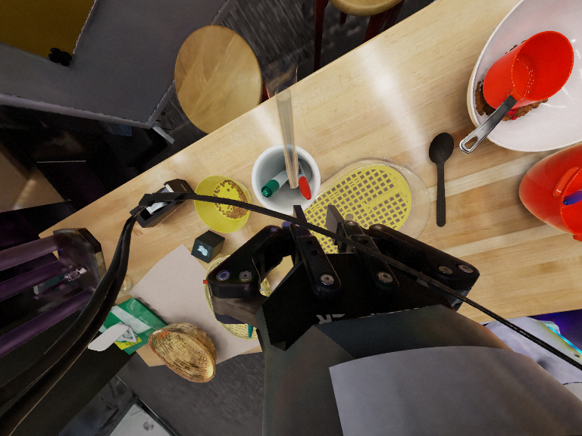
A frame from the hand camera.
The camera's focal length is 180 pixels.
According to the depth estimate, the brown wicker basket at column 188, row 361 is 58.9 cm from the camera.
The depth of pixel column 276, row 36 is 106.3 cm.
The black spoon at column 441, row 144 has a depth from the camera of 29.4 cm.
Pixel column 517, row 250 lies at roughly 32.9 cm from the camera.
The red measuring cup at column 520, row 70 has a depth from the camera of 23.6 cm.
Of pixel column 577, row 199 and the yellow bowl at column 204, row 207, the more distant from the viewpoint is the yellow bowl at column 204, row 207.
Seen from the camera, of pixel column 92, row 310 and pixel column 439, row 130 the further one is pixel column 439, row 130.
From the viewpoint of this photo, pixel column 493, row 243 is 33.2 cm away.
